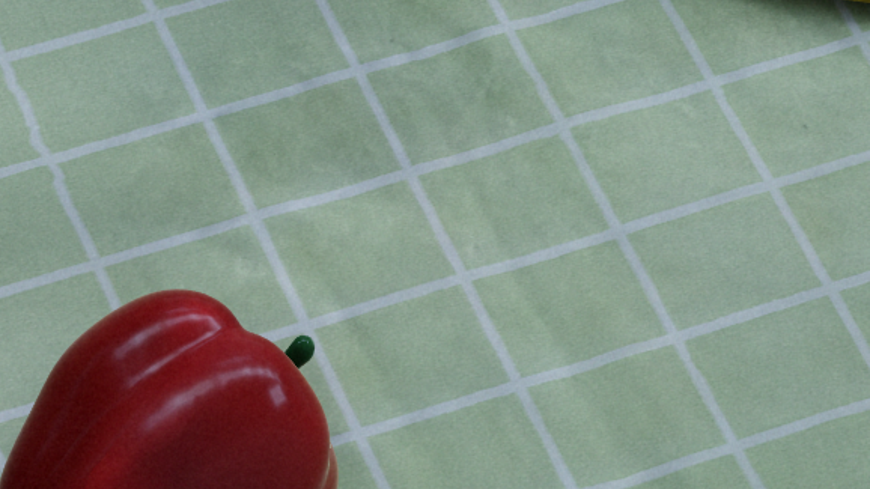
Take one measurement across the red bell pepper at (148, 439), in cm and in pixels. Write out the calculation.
Physical span ≈ 8.2 cm
Edge pixels: (16, 439), (329, 439)
Span in pixels = 329 - 16 = 313 px
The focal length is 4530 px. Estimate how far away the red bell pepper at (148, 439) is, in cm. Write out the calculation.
Depth = focal length × physical span / span in pixels = 4530 × 8.2 / 313 = 118.7 cm
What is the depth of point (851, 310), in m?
1.27
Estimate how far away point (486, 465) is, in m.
1.23
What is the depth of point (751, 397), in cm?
124.7
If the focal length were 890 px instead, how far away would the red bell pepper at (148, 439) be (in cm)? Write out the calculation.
Depth = focal length × physical span / span in pixels = 890 × 8.2 / 313 = 23.3 cm
